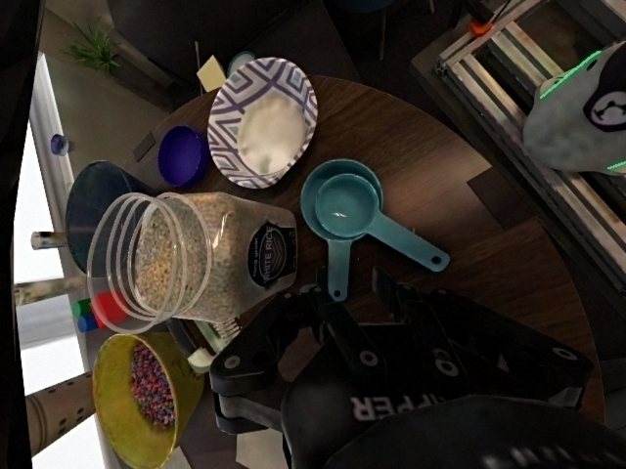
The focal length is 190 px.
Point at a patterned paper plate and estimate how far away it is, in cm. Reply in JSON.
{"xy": [252, 150], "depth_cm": 26.8}
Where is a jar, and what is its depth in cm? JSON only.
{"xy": [114, 264], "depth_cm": 14.6}
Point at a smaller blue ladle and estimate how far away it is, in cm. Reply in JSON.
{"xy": [357, 211], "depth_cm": 21.5}
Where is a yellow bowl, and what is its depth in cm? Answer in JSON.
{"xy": [115, 416], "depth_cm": 28.7}
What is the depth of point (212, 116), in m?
0.25
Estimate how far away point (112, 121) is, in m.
1.05
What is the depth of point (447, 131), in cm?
19.4
